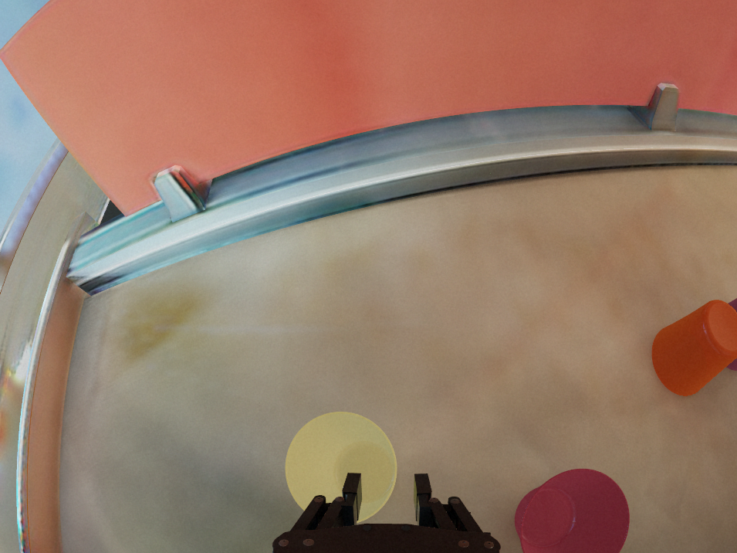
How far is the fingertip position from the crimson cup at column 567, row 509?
0.175 m

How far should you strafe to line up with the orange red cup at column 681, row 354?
right 0.256 m

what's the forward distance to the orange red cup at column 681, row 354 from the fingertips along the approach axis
0.070 m

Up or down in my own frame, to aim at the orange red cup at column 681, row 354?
up

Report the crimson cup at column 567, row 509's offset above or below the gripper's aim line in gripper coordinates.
down 0.070 m

